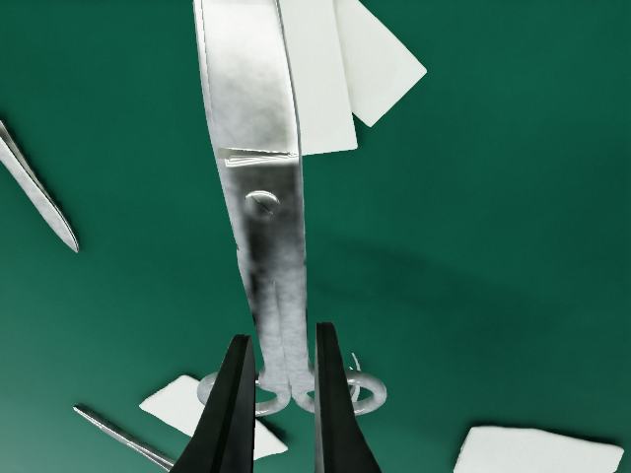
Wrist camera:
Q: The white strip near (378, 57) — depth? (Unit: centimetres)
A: about 11.5 cm
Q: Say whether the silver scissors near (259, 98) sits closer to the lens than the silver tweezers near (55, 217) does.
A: yes
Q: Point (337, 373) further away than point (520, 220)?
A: no
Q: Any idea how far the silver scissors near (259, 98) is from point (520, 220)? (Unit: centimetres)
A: about 11.5 cm
